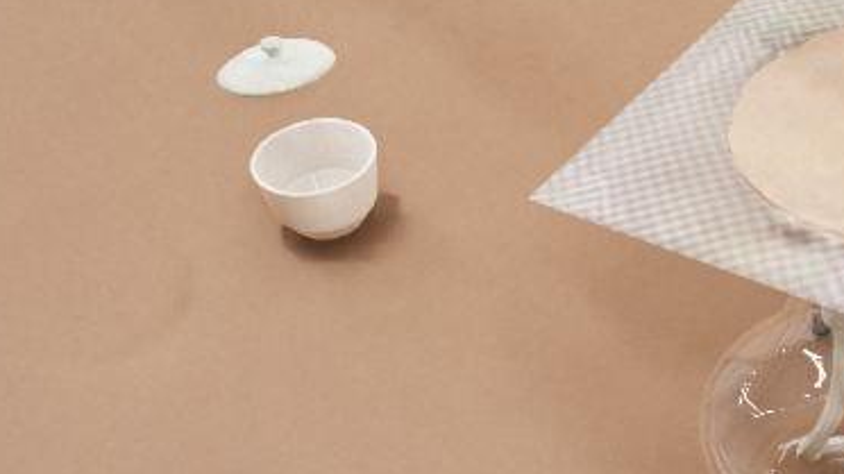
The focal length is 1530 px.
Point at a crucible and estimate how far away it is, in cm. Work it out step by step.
Position in the image: (330, 171)
Endpoints: (254, 179), (376, 179)
Span in pixels = 376 - 254 = 122 px
True span ≈ 4.1 cm
Distance from the camera = focal length × true span / span in pixels = 1530 × 4.1 / 122 = 51.4 cm
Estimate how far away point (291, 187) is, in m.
0.537
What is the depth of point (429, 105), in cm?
58.2
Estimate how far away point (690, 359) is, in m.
0.448
